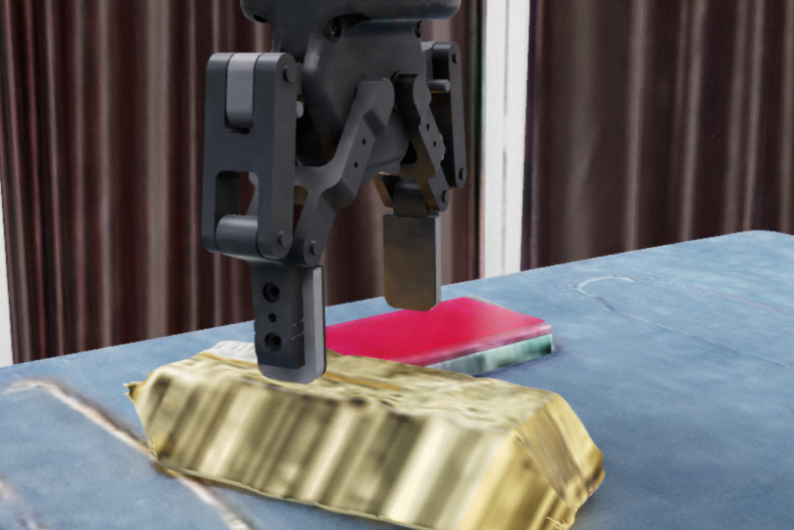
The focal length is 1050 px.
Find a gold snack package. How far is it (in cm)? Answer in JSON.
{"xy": [216, 424], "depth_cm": 38.6}
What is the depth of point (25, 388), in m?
0.50
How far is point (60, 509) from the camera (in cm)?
37.7
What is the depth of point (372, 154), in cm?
35.7
